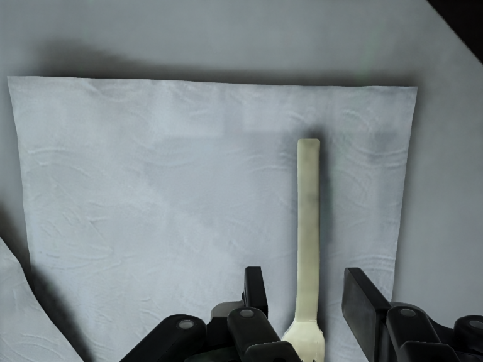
L/R of the spot at 207,116 w.r.t. gripper: Left
gripper-frame in-plane end effector move to the spot at 321,39: Right 0.5 inches; up 4.2 inches
nearer to end effector the spot at 361,55 vs the cream fork: The cream fork
the spot at 321,39 depth along approach from the fingertips: 1.1 inches
the spot at 207,116 approach depth from the gripper tips: 1.0 inches
